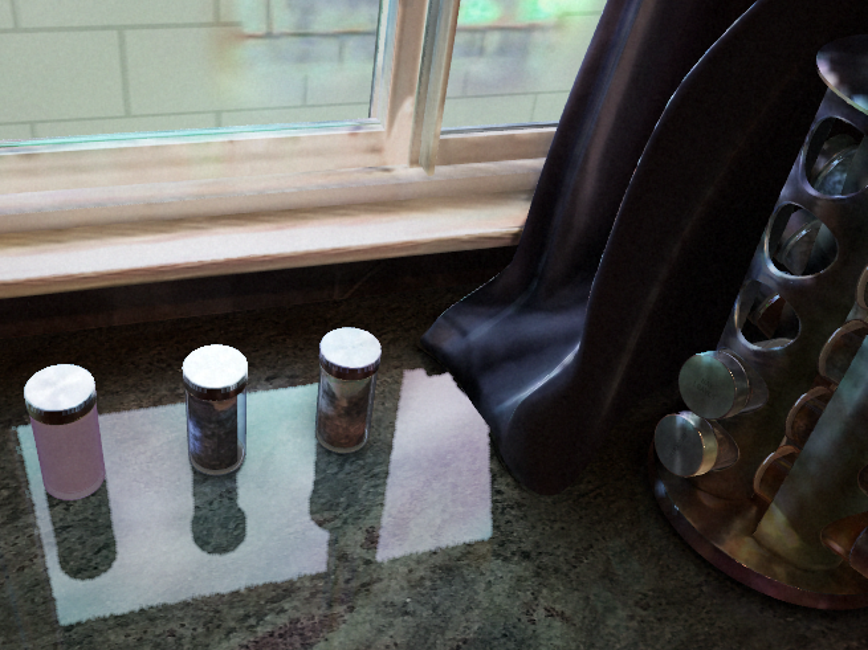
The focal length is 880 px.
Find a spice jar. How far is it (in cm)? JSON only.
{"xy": [225, 389], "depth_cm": 59.5}
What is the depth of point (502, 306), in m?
0.784
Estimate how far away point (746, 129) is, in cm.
64.1
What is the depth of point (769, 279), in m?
0.542
